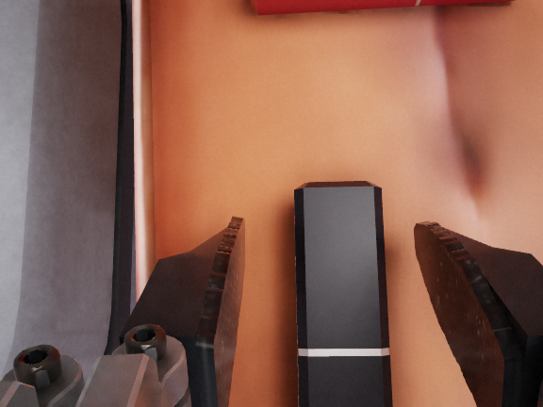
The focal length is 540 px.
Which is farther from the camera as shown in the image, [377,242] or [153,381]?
[377,242]

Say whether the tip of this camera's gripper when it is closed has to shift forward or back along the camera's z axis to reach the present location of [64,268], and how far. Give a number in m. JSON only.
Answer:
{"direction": "forward", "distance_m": 0.254}

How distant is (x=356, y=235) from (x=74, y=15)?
372mm

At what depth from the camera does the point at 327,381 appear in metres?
0.121

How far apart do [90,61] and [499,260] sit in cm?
42.2

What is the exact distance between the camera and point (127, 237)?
53.0cm

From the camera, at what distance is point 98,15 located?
47.1 centimetres

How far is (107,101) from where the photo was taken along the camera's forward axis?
492 mm

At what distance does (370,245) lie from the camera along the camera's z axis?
0.125 m

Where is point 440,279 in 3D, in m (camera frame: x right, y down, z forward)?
(0.034, 0.015, 0.110)

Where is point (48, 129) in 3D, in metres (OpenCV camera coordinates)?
(-0.159, -0.053, 0.384)

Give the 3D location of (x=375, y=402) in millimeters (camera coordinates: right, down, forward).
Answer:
(23, 44, 119)

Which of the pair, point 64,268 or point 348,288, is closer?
point 348,288

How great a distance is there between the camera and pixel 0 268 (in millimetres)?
346

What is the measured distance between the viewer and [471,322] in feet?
0.299

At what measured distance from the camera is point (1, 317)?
343 mm

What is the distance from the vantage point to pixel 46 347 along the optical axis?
0.068 m

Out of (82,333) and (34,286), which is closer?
(34,286)

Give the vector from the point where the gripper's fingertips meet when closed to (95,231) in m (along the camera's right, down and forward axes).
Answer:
(-0.162, 0.016, 0.318)

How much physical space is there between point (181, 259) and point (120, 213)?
0.427 m

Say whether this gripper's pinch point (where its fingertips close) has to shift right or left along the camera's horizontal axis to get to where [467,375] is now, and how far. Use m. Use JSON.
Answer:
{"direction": "right", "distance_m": 0.020}

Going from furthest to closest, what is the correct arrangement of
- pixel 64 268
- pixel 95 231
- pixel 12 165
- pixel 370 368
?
pixel 95 231, pixel 64 268, pixel 12 165, pixel 370 368

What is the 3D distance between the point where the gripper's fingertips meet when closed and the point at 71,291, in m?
0.317

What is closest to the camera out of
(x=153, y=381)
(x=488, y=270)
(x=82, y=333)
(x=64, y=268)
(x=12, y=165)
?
(x=153, y=381)

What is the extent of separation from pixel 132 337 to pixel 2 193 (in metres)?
0.326

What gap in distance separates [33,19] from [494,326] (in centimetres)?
39.0

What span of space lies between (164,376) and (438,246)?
65 millimetres
